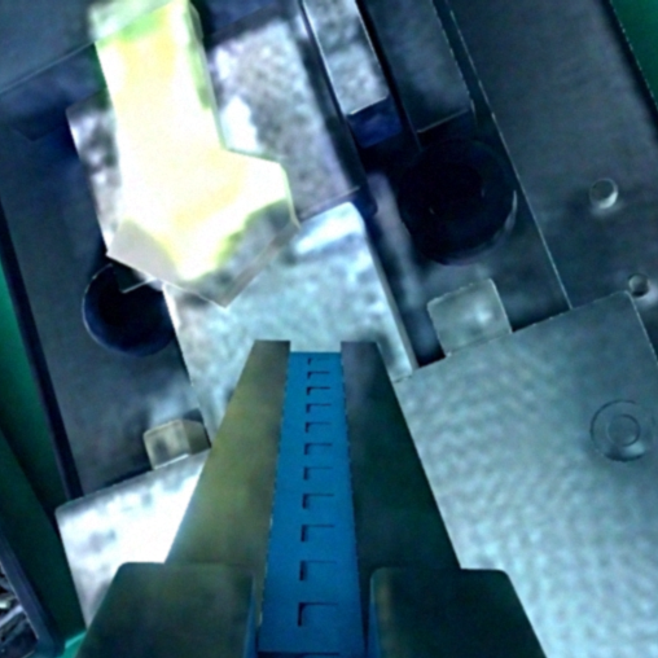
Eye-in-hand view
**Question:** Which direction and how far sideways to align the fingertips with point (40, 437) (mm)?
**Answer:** 91 to the left

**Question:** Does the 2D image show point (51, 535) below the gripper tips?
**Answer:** yes

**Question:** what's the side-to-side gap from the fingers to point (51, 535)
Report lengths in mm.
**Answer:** 83 to the left

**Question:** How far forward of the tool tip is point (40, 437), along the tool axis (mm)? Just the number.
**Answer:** 173

